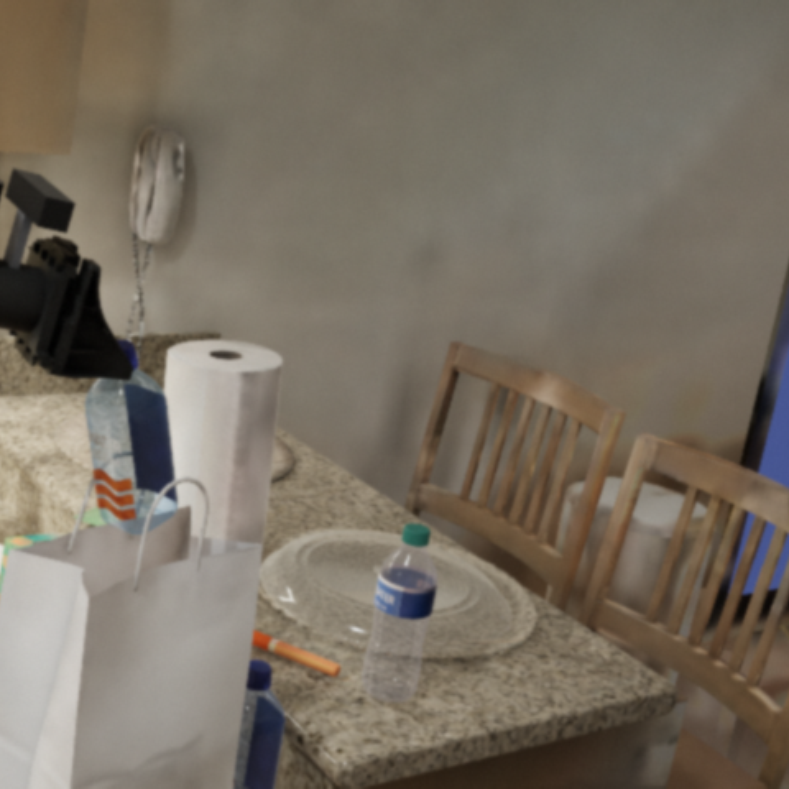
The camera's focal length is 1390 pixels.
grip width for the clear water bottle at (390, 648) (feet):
0.2
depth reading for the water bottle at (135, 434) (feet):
4.0
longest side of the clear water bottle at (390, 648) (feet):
0.6
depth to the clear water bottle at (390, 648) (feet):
5.0
